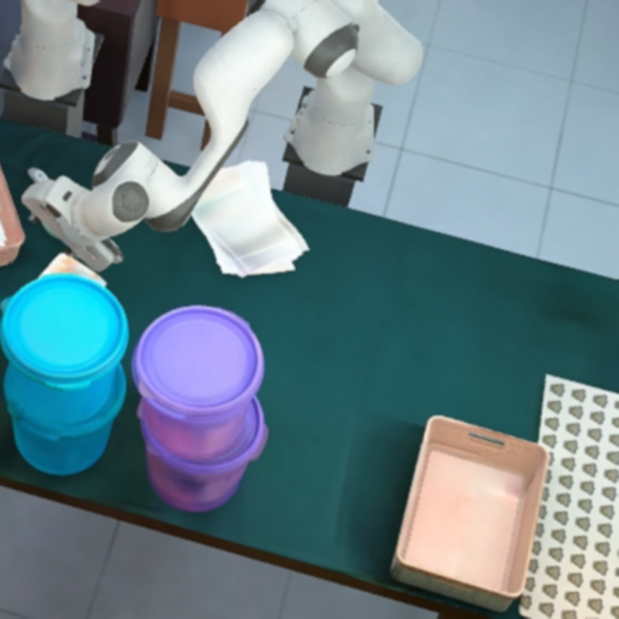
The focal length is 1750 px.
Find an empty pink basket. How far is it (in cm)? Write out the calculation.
Position in the image: (452, 480)
Opposite edges: (457, 581), (493, 431)
Span in the image = √((493 - 457)² + (581 - 431)²) = 154 px
Actual span ≈ 28.1 cm
Depth = focal length · actual span / span in the image = 1750 · 28.1 / 154 = 319.3 cm
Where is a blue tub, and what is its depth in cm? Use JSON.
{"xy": [27, 387], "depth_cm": 290.6}
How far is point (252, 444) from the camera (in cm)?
296.7
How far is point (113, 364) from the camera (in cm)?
285.8
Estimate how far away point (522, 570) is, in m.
2.996
